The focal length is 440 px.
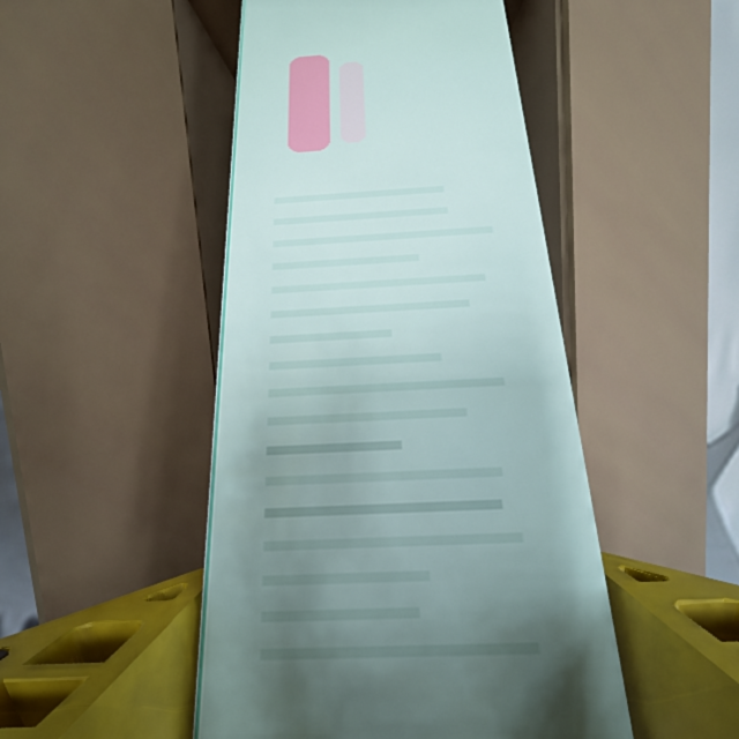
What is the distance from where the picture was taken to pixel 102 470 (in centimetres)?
9.8

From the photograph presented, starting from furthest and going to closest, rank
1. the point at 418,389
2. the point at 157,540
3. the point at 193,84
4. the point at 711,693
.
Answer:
1. the point at 193,84
2. the point at 157,540
3. the point at 418,389
4. the point at 711,693

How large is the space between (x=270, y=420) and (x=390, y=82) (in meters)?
0.084

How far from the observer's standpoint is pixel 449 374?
3.24 inches

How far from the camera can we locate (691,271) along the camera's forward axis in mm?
141

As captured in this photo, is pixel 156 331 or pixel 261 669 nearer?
pixel 261 669

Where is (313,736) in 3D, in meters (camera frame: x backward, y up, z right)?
(-0.067, -0.056, -0.009)

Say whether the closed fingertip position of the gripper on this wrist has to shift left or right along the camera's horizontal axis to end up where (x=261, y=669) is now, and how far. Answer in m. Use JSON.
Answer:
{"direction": "left", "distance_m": 0.023}

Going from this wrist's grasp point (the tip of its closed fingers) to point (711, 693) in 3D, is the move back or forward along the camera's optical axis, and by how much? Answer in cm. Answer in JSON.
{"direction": "back", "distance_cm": 3.8}

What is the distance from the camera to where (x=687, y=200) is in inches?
5.42

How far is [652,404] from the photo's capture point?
14.0 cm

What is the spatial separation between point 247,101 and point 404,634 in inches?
4.60

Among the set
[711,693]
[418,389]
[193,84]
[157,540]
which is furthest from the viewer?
[193,84]

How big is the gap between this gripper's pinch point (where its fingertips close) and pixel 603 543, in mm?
83

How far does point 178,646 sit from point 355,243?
78mm

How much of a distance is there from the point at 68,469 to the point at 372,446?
64mm

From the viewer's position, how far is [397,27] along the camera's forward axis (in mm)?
109

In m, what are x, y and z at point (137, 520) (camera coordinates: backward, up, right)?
(-0.106, -0.036, -0.056)

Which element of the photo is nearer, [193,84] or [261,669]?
[261,669]

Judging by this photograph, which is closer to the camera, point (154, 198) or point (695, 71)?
point (154, 198)

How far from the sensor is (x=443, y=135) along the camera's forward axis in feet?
0.323

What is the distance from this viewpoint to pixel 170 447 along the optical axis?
116 millimetres

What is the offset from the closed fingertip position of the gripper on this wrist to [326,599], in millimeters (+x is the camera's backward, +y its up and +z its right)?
(17, 5, -13)

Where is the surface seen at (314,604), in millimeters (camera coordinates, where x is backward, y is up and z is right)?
(-72, -39, -9)

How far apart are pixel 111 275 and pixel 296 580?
79mm

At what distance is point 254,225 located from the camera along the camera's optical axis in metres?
0.094

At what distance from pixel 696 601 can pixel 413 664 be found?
1.70 inches
